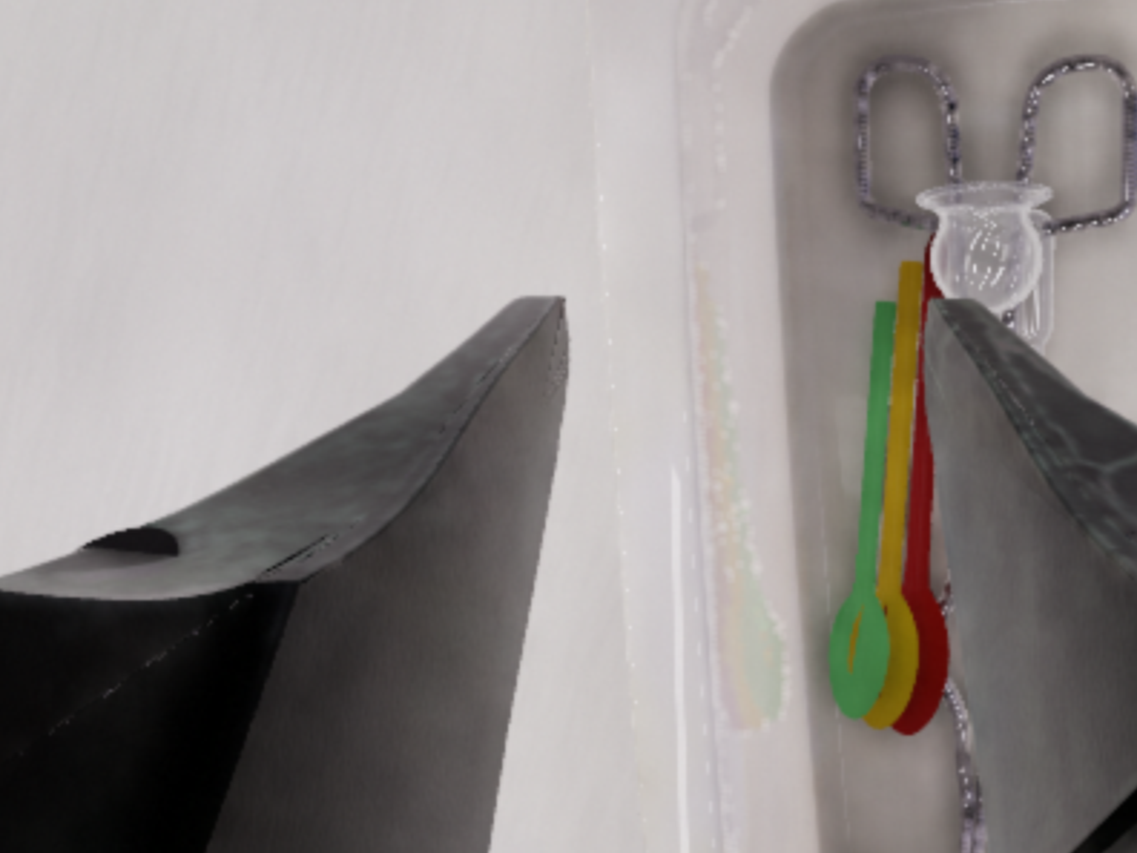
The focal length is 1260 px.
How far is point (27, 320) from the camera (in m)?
0.381
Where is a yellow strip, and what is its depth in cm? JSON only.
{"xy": [908, 291], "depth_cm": 36.6}
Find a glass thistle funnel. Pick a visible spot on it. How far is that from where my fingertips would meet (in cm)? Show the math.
Where the fingertips would meet: pixel (753, 283), depth: about 14.3 cm
Glass thistle funnel: pixel (1000, 257), depth: about 32.5 cm
Ahead = object depth - fingertip depth = 32.5 - 14.3 = 18.2 cm
Right of the fingertips: about 6.4 cm
Down from the fingertips: about -0.8 cm
Distance = sqrt(ahead^2 + right^2 + down^2) = sqrt(18.2^2 + 6.4^2 + (-0.8)^2) = 19.3 cm
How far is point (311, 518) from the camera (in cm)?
8.3
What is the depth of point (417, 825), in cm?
9.4
